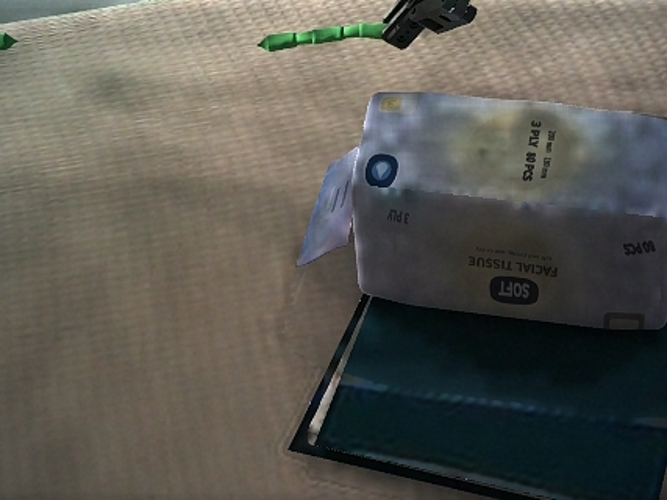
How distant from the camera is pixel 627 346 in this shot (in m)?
1.042

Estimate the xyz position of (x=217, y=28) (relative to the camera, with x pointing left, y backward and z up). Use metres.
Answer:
(0.092, -1.317, 0.177)

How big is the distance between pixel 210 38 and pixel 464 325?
37.6 cm

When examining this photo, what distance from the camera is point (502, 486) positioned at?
0.975 meters

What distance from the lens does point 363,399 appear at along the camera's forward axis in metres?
1.028

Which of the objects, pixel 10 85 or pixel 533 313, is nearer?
pixel 533 313

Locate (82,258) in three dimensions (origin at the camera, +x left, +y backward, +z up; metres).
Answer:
(0.176, -1.151, -0.006)

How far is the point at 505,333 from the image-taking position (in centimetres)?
105.6

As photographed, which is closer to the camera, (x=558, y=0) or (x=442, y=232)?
(x=442, y=232)

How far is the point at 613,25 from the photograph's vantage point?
1.287m

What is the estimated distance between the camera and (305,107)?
1.245 meters

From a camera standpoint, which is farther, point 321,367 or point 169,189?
point 169,189

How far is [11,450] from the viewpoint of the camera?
40.92 inches

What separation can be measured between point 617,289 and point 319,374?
19.9 cm

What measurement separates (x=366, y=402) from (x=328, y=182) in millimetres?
167

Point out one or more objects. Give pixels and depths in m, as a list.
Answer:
- green stick [308,38]: 1.233 m
- tissue pack [469,180]: 0.992 m

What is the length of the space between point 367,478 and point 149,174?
0.320m

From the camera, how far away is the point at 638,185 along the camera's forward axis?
0.980 m
